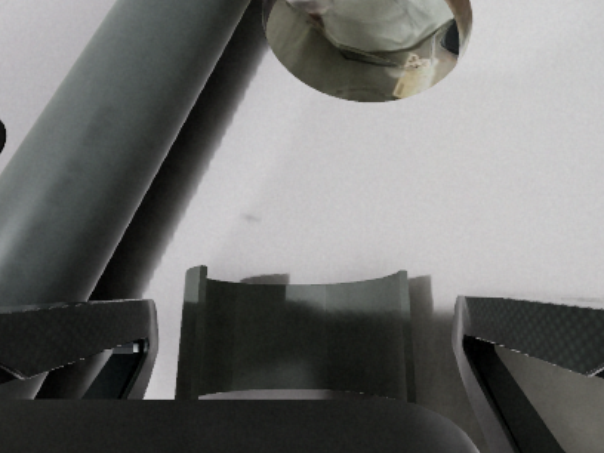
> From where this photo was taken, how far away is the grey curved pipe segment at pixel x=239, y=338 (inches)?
Roughly 4.4 inches from the viewpoint.
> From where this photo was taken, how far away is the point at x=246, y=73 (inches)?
Roughly 5.6 inches from the viewpoint.
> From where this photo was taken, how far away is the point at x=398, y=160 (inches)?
Roughly 5.2 inches from the viewpoint.
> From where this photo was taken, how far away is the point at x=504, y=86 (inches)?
Roughly 5.5 inches from the viewpoint.
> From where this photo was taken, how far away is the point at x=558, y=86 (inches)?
Roughly 5.5 inches from the viewpoint.
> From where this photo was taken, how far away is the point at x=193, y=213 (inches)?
Roughly 5.0 inches from the viewpoint.
